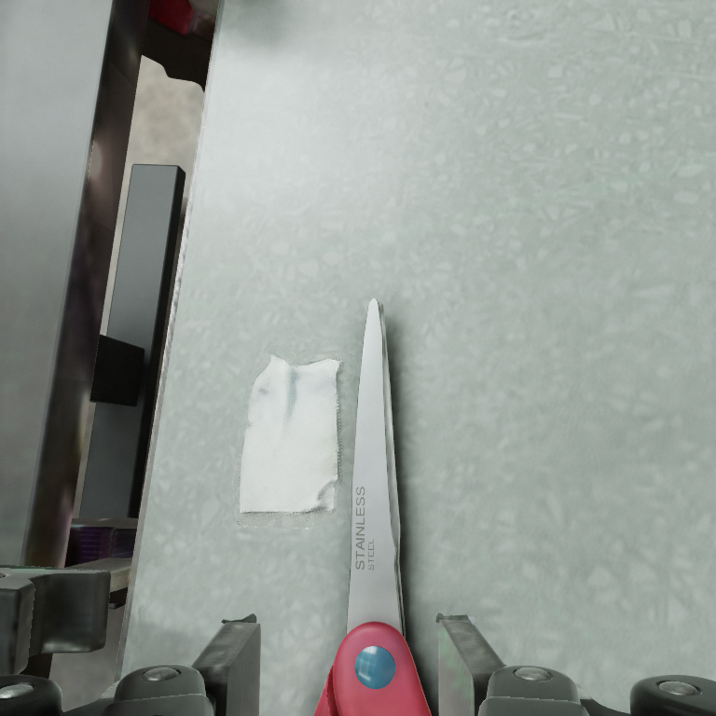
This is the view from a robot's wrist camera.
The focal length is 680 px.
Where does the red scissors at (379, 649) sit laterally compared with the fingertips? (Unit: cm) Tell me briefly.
Should be 0.7 centimetres right.

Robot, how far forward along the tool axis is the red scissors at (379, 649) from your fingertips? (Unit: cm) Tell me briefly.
Approx. 1.9 centimetres.

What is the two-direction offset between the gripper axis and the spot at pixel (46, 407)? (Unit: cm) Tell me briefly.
Shift 8.2 centimetres left and 5.7 centimetres up.

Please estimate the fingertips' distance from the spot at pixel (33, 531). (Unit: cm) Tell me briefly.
9.4 centimetres from the fingertips.

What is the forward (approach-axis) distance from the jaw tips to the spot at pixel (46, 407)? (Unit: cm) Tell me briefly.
About 3.4 centimetres, forward only.

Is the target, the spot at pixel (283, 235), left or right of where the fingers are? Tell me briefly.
Going by the photo, left.

